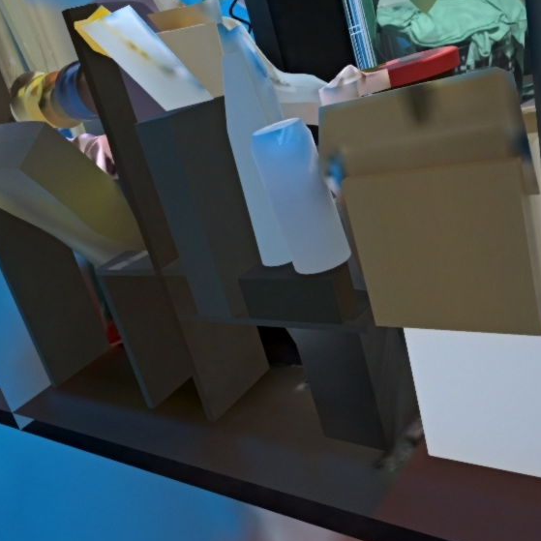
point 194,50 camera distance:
0.945 metres
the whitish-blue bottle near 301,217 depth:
0.871 metres
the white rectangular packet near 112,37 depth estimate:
0.900 metres
